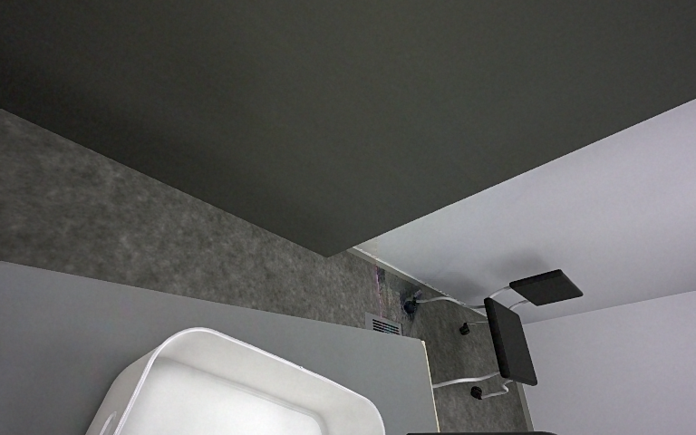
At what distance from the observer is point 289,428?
42.1 cm

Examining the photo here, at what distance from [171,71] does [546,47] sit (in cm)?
92.5

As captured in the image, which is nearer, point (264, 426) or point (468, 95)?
point (264, 426)

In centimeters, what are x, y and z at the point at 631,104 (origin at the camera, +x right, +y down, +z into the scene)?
(79.9, -31.8, 99.4)

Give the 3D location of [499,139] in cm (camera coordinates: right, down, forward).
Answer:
(47.4, -24.5, 110.1)

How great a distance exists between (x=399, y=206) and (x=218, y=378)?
1.10m

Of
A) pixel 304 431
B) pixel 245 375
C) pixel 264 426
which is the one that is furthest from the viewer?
pixel 304 431

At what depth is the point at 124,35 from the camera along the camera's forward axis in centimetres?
81.2

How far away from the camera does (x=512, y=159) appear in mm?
1183

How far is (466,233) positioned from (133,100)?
1513mm

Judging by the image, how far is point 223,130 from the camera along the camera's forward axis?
41.60 inches

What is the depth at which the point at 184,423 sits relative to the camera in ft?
1.11

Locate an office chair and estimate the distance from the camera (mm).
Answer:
(504, 346), 1842 mm

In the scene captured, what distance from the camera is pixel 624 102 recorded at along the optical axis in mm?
988

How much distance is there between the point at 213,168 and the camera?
1.20m

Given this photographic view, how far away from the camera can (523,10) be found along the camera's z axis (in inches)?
30.47

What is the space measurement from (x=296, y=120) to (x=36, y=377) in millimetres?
861

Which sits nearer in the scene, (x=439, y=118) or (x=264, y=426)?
(x=264, y=426)
